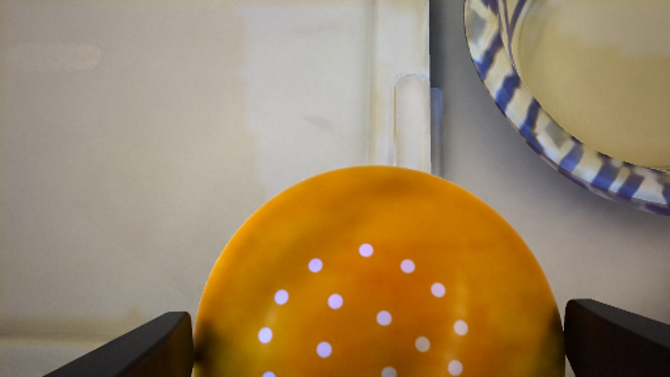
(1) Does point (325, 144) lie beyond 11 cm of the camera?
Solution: Yes
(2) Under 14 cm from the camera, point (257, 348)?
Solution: Yes
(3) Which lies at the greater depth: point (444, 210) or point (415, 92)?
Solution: Point (415, 92)
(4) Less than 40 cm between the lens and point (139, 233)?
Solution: Yes
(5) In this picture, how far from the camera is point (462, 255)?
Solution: 10.6 cm
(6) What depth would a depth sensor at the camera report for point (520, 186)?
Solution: 23.8 cm
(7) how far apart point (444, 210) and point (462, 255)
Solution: 1.0 cm
